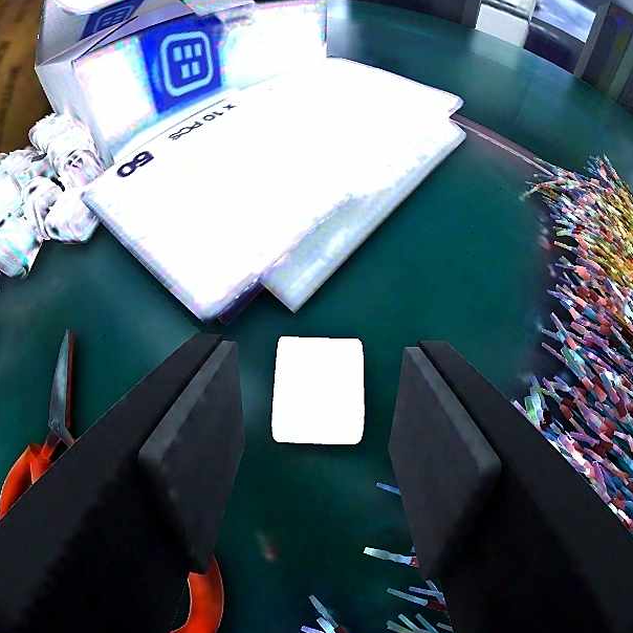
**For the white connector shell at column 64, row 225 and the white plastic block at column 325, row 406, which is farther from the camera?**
I'd go with the white connector shell.

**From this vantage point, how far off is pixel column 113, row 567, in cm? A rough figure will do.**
I'd say 2 centimetres.

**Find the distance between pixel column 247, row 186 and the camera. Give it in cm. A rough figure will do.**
Approximately 11 centimetres.

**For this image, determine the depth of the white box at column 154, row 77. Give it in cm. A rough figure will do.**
I'd estimate 11 centimetres.

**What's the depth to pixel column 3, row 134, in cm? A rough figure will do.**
I'd say 13 centimetres.

